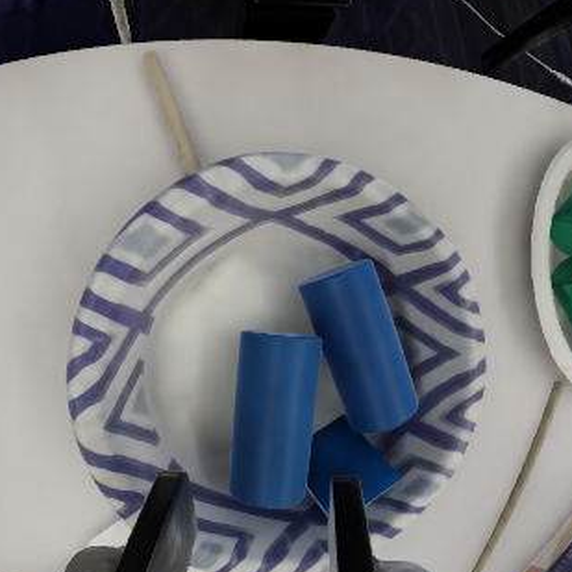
What's the z-distance of the blue cylinder block @ 278,413 from the camera? -> I'd estimate 130 mm.
What's the z-distance of the thin stick @ 539,439 from the camera? -> I'd estimate 193 mm.
What's the z-distance of point 186,397 from the camera? -> I'd estimate 149 mm.
What's the z-distance of point 278,282 from the camera? -> I'd estimate 162 mm.
